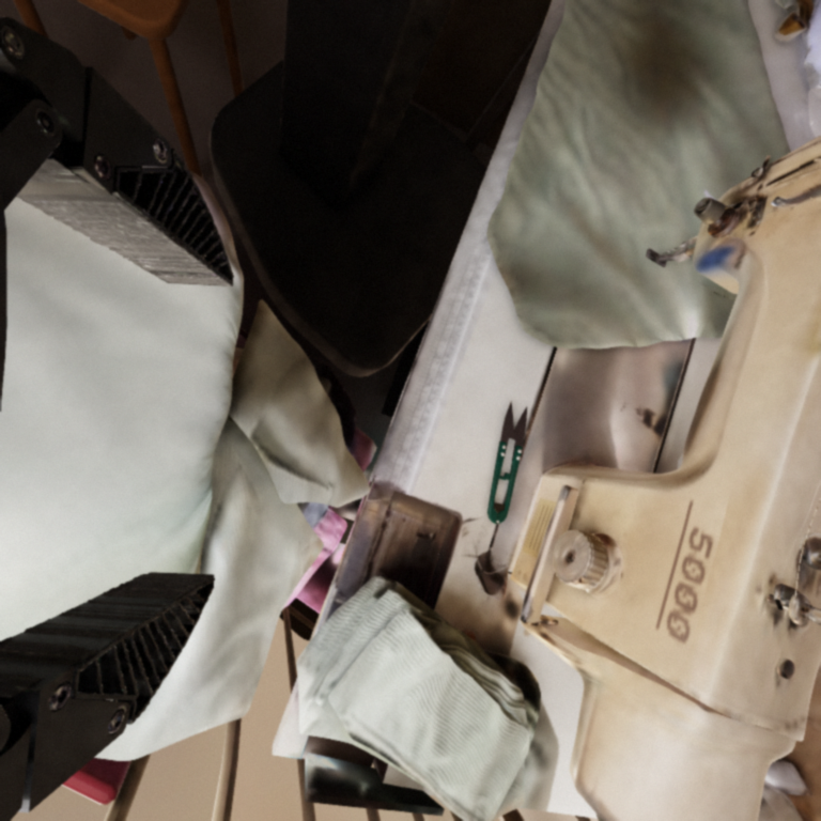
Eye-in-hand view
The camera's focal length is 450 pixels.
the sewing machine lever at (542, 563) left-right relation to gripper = Right.
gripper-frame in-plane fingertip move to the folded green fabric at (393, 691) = 5.3 centimetres to the right; 20.7 centimetres down.
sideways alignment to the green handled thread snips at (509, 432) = 16.4 centimetres to the right.
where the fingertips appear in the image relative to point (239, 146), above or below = Below.
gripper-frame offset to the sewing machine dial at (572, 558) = 19.9 centimetres to the right; 10.5 centimetres down; 20.0 centimetres forward.
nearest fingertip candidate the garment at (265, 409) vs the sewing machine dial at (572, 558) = The garment.
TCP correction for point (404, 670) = 6.2 centimetres to the right; 19.2 centimetres down.
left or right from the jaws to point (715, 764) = Right.
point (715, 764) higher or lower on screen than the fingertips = Lower.
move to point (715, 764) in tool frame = 26.1 centimetres to the right; 20.7 centimetres down; 11.8 centimetres forward.
